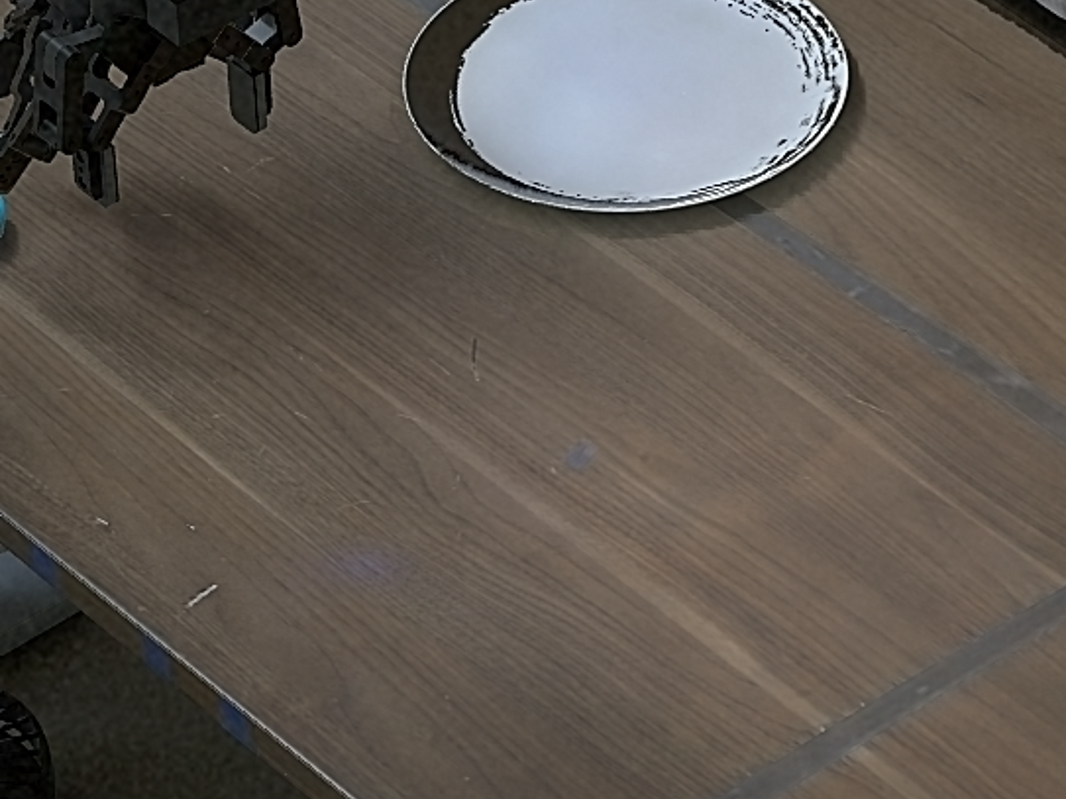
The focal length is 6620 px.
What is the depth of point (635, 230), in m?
3.804
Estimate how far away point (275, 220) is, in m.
3.801
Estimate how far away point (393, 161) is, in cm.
384.7
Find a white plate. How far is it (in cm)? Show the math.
Pixel: (525, 71)
Edge pixels: (402, 79), (847, 79)
Span in pixels = 847 − 402 = 445 px
Real span ≈ 26.1 cm
Distance = focal length × real span / span in pixels = 6620 × 26.1 / 445 = 388.3 cm
